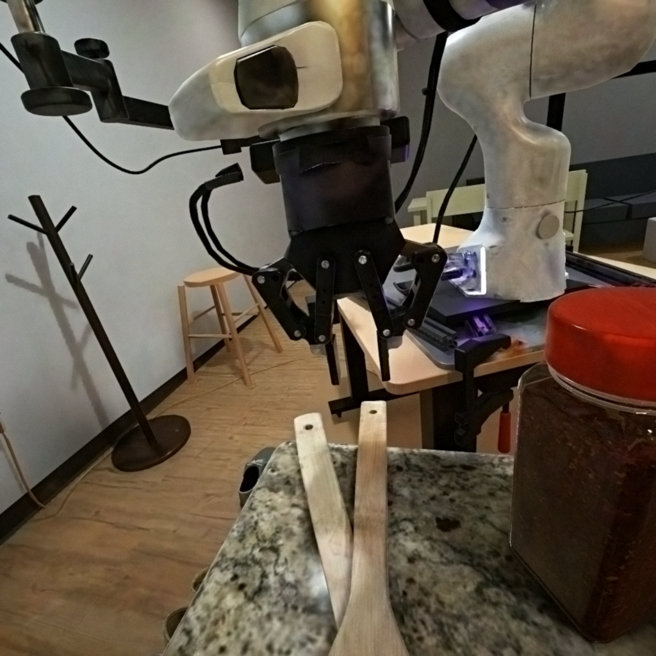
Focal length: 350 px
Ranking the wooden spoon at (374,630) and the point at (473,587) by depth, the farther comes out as the point at (473,587).
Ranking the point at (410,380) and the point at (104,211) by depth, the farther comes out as the point at (104,211).
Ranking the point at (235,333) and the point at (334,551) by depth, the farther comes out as the point at (235,333).
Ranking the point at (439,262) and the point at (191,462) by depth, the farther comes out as the point at (191,462).
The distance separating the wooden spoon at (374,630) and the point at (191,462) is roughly 63.2 inches.
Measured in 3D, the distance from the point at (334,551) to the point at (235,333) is 74.5 inches.
